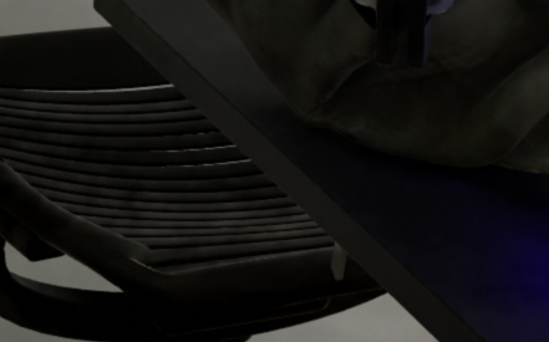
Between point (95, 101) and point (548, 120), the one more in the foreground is point (548, 120).
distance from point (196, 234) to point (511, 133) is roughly 0.6m
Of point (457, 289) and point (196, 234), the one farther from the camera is point (196, 234).
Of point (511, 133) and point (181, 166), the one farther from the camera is point (181, 166).
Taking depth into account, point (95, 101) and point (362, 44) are 0.9m apart.
